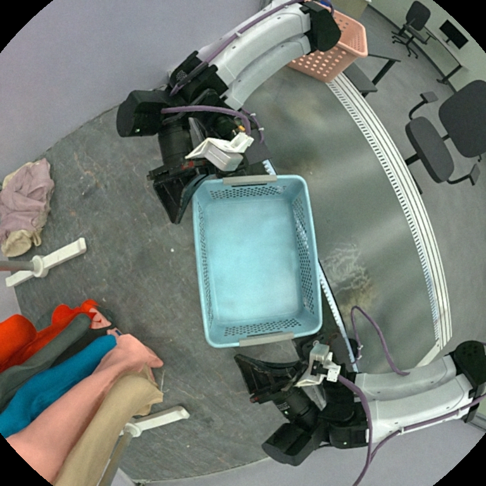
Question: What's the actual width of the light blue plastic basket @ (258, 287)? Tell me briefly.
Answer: Something like 21.5 cm.

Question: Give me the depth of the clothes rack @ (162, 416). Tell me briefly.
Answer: About 36.8 cm.

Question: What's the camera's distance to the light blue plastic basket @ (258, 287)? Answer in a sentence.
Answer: It's 44.4 cm away.

